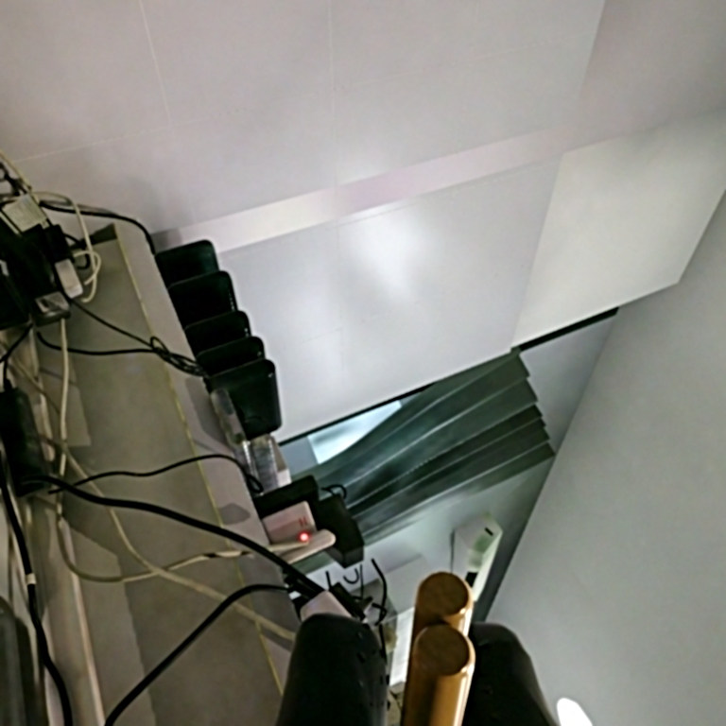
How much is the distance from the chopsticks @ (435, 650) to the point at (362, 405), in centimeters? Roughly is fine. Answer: 183 cm
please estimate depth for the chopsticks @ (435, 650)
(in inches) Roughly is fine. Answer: 2 in
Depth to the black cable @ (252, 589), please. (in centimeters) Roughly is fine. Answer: 59 cm
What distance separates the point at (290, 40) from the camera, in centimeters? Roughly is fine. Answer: 102 cm
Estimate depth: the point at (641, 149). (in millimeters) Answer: 1647 mm
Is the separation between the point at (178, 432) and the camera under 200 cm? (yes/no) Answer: yes
